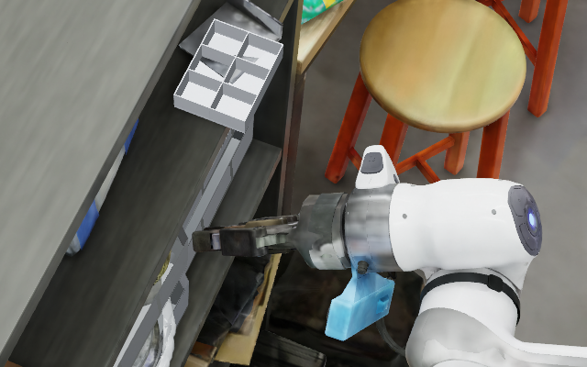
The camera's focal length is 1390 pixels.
- camera range to the white compartment tray at pixel x=214, y=103 (m): 1.6
- the stool at pixel x=481, y=78 camera depth (m): 2.7
- range to pixel x=90, y=226 (m): 1.5
- the stool at pixel x=481, y=78 / the white compartment tray at pixel x=214, y=103 distance (m): 1.2
- distance camera to pixel x=352, y=354 (m): 2.6
- pixel x=368, y=223 range from camera (m): 1.3
- depth excess of pixel x=282, y=274 over pixel x=248, y=240 (m): 1.3
- depth at pixel x=465, y=355 (m): 1.3
